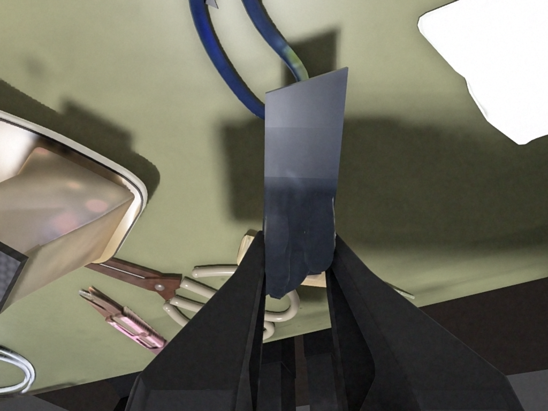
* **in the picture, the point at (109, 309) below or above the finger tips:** Below
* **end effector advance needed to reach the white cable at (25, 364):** 2.7 inches
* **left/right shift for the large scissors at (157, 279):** Left: 3.9 inches
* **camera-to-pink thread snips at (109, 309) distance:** 10.8 inches
